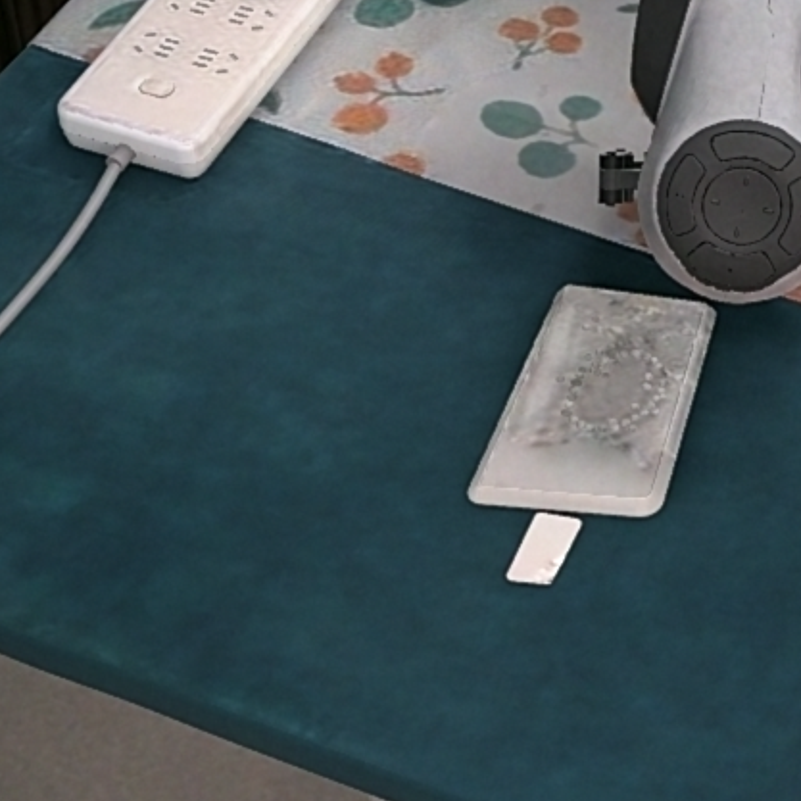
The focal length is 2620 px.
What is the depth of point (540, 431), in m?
1.304
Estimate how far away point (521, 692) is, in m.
1.200
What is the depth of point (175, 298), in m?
1.391
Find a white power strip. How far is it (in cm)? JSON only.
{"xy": [206, 50], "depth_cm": 149.0}
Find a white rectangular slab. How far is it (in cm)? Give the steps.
Location: (598, 413)
Opposite edges: (517, 382), (683, 429)
Size in the image = sqrt((683 - 517)**2 + (429 - 382)**2) = 173 px
True size ~ 8.9 cm
Depth = focal length * true size / size in the image = 2620 * 8.9 / 173 = 134.8 cm
